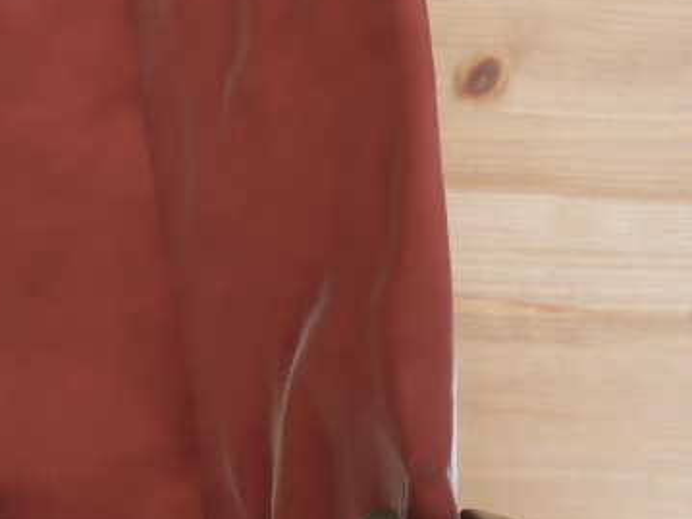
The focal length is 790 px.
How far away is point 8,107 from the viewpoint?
0.270m

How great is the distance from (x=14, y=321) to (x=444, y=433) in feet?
0.576

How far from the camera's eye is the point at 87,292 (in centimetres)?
25.7

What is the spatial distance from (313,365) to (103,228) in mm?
105

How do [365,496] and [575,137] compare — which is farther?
[575,137]

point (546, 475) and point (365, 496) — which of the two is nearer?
point (365, 496)

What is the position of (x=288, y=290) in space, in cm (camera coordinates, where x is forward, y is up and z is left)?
(20.7, -0.8, 1.5)

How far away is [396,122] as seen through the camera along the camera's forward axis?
17.3cm

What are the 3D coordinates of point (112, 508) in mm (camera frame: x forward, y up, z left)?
(249, -78, 74)

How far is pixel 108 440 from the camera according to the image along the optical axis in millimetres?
257

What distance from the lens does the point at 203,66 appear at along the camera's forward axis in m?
0.231

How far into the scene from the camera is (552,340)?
12.60 inches

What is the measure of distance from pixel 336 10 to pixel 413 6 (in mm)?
25

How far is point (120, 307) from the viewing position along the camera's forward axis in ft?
0.830

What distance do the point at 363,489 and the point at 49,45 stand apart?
189 mm

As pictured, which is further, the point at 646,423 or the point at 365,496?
the point at 646,423

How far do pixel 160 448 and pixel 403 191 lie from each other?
131 millimetres

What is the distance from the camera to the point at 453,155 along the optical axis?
0.321m

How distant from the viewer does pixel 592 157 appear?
1.073 ft

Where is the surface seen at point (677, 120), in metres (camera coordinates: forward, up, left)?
(0.332, 0.057, -0.134)

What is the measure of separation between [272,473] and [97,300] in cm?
8.6
